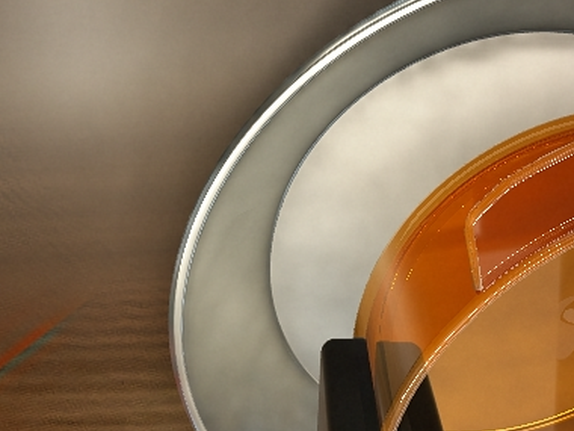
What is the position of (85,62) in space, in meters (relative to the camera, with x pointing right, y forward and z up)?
(-0.036, 0.166, 0.027)

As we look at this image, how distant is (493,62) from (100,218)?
0.080 m

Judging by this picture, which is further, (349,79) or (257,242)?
(257,242)

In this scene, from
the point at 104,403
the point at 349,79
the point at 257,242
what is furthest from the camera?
the point at 104,403

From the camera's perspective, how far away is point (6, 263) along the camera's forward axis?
18.5 centimetres

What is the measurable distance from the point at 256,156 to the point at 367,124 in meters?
0.029

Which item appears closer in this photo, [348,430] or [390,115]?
[348,430]

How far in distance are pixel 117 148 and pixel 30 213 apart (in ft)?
0.072

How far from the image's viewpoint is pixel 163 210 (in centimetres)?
18.3

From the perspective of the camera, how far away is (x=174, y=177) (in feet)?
0.589

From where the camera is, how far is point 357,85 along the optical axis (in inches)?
6.52

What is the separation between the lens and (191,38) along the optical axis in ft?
0.546

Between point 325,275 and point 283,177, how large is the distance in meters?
0.027

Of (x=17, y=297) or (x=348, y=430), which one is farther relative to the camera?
(x=17, y=297)

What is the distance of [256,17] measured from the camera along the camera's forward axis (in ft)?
0.544

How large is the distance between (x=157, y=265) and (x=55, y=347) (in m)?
0.030

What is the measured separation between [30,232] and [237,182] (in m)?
0.049

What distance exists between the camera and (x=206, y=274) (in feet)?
0.550

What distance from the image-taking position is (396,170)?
7.14 inches

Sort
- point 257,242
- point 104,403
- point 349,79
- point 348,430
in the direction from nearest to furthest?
point 348,430
point 349,79
point 257,242
point 104,403

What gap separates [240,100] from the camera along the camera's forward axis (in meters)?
0.173

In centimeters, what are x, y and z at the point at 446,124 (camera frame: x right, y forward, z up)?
(3.0, 17.8, 1.7)

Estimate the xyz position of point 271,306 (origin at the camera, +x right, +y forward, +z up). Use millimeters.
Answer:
(-3, 194, -19)
